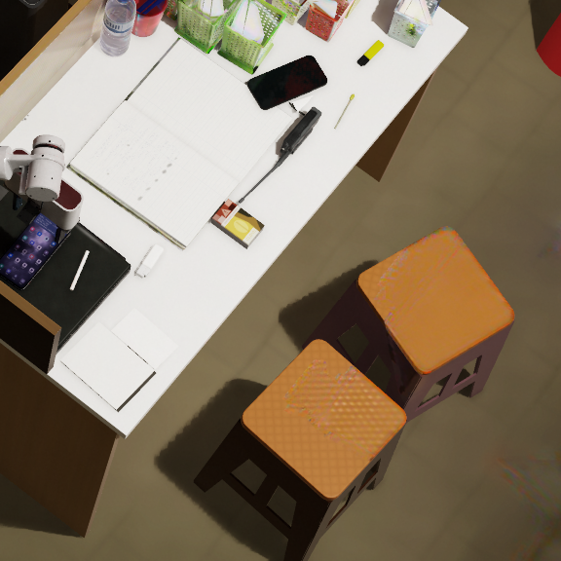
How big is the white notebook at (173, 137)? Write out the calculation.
Actual span ≈ 29.4 cm
Edges: (125, 98), (234, 187)
Span in the image = √((234 − 125)² + (187 − 98)²) = 141 px
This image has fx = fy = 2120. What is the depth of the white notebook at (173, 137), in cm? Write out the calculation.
Distance = focal length × actual span / span in the image = 2120 × 29.4 / 141 = 442.0 cm
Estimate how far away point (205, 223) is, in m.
4.26
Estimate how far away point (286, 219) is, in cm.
429.5
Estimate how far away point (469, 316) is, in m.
4.63
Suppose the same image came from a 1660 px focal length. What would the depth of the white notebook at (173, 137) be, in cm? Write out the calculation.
Distance = focal length × actual span / span in the image = 1660 × 29.4 / 141 = 346.1 cm
